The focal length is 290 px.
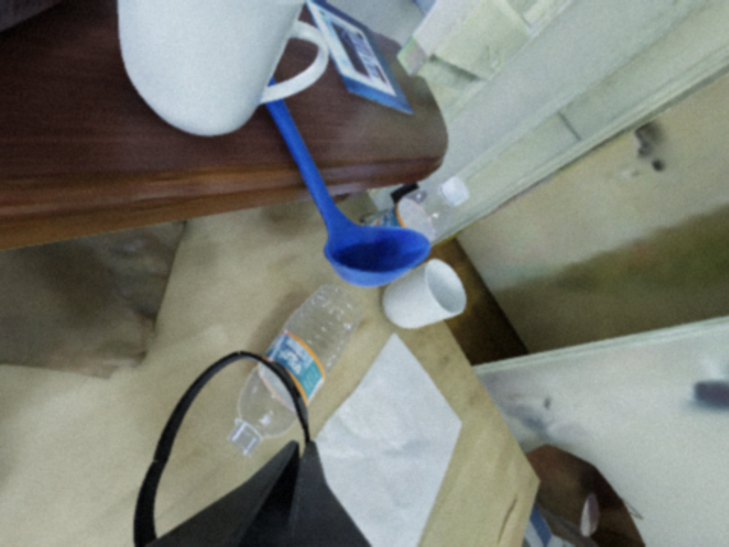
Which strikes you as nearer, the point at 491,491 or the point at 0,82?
the point at 0,82

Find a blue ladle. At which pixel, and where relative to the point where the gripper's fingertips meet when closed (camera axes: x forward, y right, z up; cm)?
(380, 252), offset (16.0, 3.3, 7.9)

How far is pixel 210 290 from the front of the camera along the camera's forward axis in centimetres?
30.2

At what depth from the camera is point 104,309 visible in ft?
0.77

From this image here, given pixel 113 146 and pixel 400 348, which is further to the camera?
pixel 400 348

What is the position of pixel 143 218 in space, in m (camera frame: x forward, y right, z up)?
(0.167, -0.140, 0.035)

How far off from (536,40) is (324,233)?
0.58m

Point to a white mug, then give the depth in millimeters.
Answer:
[169,49], 131 millimeters

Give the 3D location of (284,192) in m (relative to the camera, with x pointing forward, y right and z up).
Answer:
(0.241, -0.070, 0.069)

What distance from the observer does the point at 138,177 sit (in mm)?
152

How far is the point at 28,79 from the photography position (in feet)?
0.44

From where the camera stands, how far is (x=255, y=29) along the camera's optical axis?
0.437 ft

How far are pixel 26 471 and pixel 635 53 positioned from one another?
1800mm

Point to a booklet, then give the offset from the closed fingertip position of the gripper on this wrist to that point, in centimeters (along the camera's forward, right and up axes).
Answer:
[378,84], offset (30.1, 3.7, 31.8)

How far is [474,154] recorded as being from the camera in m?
1.57

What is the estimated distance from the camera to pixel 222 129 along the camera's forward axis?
18.0 centimetres

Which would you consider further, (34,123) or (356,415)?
(356,415)

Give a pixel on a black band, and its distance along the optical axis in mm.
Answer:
[146, 512], 79 mm

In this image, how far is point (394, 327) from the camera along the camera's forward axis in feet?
1.51

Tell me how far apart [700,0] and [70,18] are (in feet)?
5.47

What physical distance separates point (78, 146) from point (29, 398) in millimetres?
193
